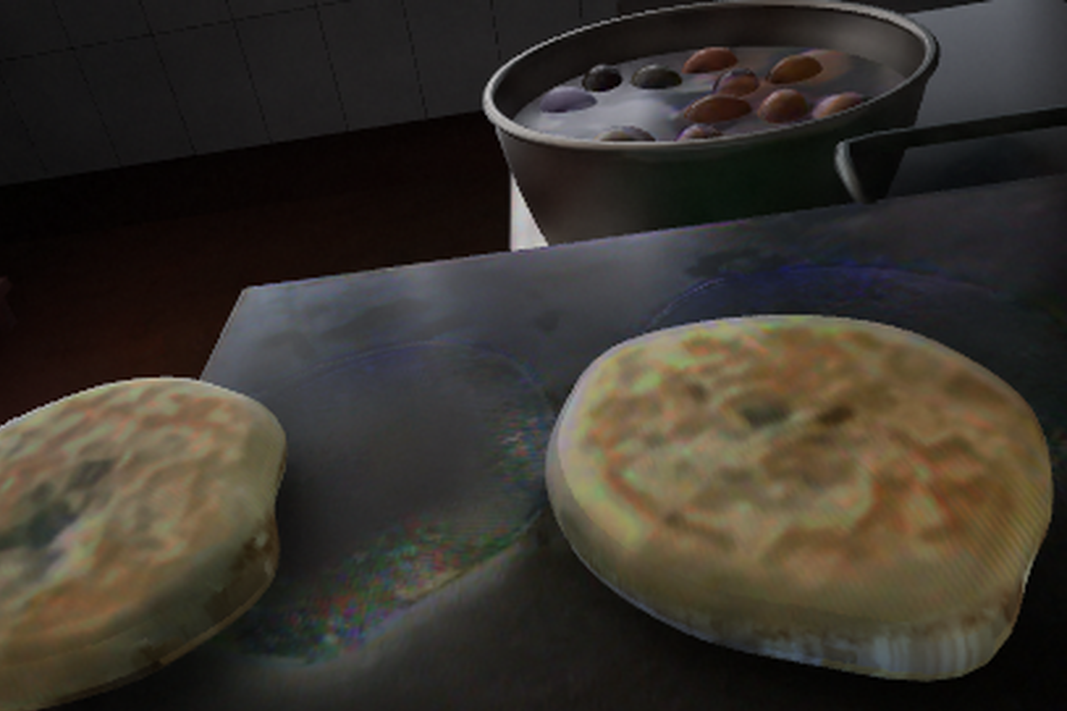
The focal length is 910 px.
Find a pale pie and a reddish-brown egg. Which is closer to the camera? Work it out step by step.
Pale pie: at (840, 439), depth ≈ 22.3 cm
Reddish-brown egg: at (701, 59), depth ≈ 70.8 cm
Compare the depths: 22.3 < 70.8
Closer to the camera: pale pie
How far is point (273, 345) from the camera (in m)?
0.357
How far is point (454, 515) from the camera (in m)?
0.260
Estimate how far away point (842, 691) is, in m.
0.195
